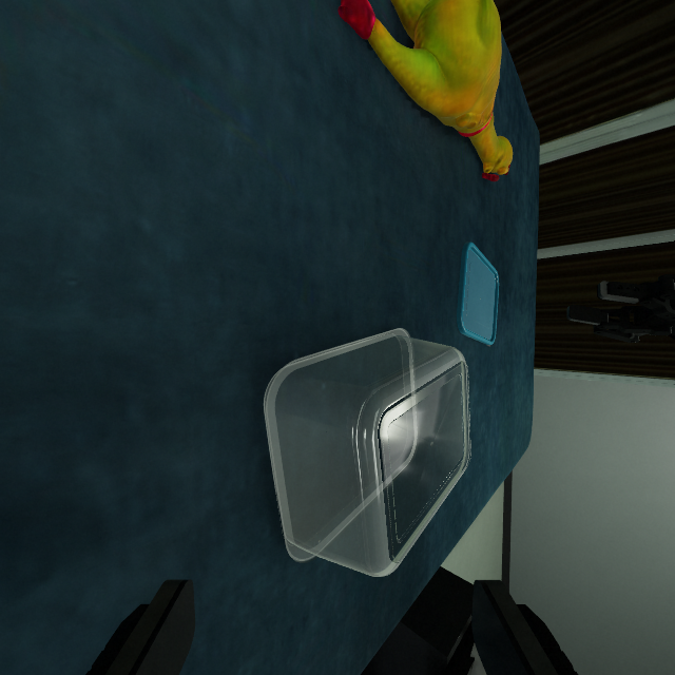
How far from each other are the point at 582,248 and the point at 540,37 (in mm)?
705

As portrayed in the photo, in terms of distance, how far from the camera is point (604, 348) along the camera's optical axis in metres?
1.100

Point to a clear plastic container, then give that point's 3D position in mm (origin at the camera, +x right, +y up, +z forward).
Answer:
(416, 406), at (40, -35, 149)

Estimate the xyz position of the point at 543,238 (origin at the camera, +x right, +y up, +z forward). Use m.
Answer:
(0.768, 0.367, 1.101)

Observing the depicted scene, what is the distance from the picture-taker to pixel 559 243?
1102mm

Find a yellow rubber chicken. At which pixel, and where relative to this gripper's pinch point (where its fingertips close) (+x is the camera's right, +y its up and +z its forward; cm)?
(468,34), offset (9.6, 30.0, 11.8)

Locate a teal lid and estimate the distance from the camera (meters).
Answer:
(476, 308), 0.379 meters

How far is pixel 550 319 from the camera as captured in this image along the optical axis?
1.187 m

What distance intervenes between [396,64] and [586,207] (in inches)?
41.07

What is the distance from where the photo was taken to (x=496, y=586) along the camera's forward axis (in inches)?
3.32

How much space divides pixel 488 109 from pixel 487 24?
83 millimetres

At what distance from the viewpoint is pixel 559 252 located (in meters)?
1.111

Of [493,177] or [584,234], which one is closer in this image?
[493,177]

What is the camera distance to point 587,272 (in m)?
1.076

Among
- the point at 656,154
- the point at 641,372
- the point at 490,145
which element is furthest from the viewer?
the point at 641,372

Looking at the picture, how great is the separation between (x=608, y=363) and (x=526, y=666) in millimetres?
1420

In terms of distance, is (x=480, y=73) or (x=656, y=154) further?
(x=656, y=154)

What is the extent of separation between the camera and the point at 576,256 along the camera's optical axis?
1085mm

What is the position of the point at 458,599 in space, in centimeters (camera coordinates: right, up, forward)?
(17.5, -37.9, 42.8)

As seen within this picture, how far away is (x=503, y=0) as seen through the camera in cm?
59.8
